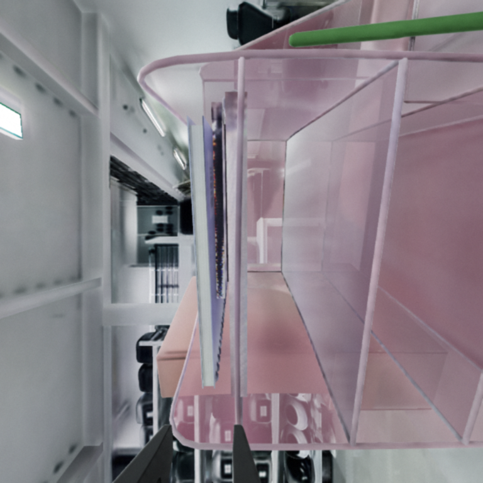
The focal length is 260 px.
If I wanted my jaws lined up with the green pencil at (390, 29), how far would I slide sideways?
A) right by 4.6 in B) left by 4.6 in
A)
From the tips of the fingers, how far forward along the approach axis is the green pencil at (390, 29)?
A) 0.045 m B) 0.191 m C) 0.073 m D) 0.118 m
D)
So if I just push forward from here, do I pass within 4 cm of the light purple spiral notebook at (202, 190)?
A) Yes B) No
B)
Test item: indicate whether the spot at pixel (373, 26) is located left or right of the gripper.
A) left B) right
B)
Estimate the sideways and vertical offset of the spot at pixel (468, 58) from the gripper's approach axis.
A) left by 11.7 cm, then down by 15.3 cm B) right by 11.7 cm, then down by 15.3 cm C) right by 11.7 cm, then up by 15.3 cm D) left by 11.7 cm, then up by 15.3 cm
C)
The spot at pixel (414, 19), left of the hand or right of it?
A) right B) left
A)
